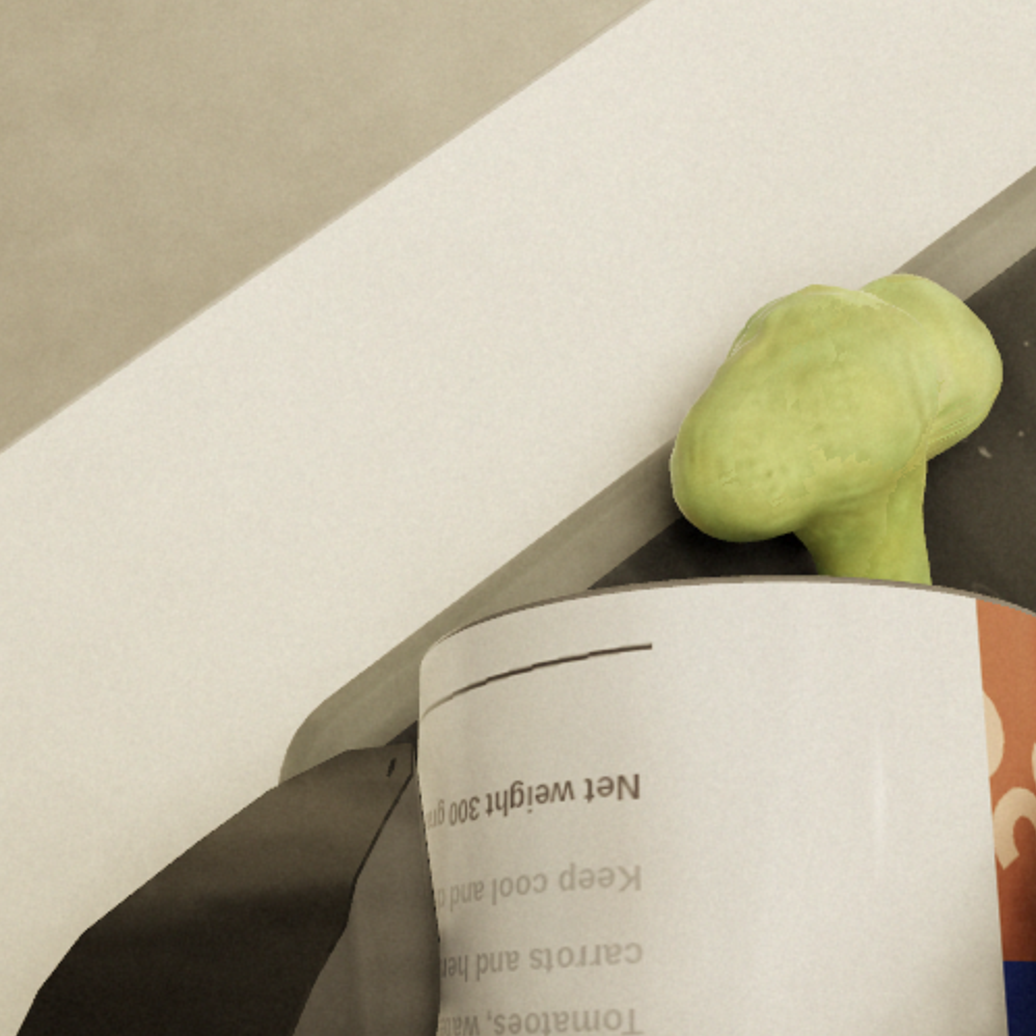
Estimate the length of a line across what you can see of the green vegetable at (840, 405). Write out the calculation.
True size ≈ 3.1 cm
Opposite edges: (795, 535), (886, 276)
Apparent size = sqrt((886 - 795)^2 + (535 - 276)^2) = 275 px
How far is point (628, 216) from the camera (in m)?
0.187
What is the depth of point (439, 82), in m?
0.848
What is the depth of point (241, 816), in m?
0.113
